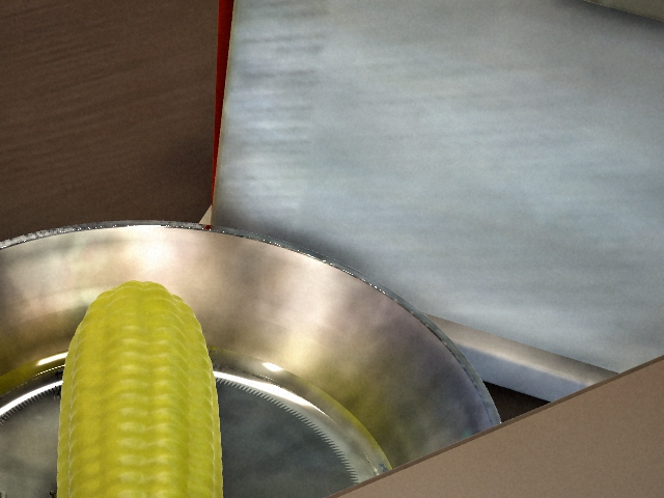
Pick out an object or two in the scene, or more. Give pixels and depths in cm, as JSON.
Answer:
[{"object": "yellow corn cob", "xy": [140, 339], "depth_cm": 44.0}]

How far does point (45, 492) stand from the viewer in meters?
0.45

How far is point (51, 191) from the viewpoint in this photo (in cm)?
53.0

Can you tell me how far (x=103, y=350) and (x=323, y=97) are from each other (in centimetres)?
7.6

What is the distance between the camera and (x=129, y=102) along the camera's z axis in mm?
564

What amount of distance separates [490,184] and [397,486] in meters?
0.20

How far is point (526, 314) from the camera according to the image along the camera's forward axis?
1.597ft

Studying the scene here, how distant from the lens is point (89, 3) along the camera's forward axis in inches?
23.57

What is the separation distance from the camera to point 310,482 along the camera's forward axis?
1.511ft

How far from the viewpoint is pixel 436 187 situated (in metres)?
0.47

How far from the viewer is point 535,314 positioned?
486 millimetres

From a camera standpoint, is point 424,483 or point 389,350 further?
point 389,350

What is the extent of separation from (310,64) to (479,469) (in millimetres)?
197

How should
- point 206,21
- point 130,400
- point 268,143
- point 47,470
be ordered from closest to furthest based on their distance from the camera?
point 130,400 < point 47,470 < point 268,143 < point 206,21

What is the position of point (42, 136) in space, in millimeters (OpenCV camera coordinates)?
(-73, -28, 548)

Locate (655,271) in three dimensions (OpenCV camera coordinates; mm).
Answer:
(70, 5, 469)

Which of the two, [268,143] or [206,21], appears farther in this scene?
[206,21]

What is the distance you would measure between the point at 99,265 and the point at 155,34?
0.405 ft
